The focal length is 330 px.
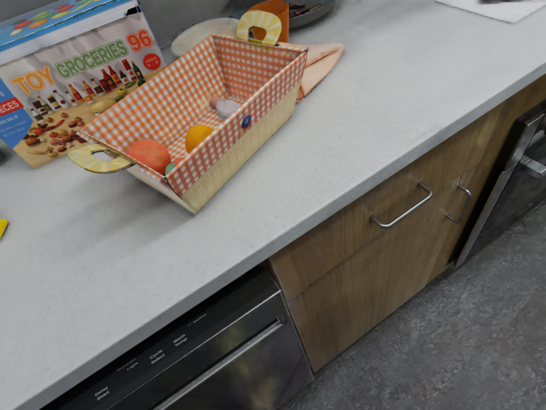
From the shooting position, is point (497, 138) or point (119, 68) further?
point (497, 138)

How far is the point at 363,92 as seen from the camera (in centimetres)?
52.1

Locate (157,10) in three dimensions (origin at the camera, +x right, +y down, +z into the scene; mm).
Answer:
(-254, -425, 721)

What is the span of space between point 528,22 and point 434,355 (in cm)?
93.1

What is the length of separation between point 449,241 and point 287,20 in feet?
2.283

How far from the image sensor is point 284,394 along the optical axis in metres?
0.859

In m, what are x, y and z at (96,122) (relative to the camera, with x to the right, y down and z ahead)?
(-0.232, -0.108, 0.432)

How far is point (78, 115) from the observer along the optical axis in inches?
20.99

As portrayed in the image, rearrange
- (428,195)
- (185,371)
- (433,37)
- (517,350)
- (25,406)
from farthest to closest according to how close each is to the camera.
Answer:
(517,350), (433,37), (428,195), (185,371), (25,406)

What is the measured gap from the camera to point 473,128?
20.32 inches

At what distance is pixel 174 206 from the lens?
0.446 m

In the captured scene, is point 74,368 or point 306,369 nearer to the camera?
point 74,368

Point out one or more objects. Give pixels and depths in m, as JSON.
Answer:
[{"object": "oven door", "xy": [508, 204], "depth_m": 0.890}]

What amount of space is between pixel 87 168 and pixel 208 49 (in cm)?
29.1

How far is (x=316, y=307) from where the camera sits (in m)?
0.642

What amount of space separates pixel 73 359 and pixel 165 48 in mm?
671

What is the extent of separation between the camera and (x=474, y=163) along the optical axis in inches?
24.16

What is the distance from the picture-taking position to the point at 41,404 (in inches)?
13.35
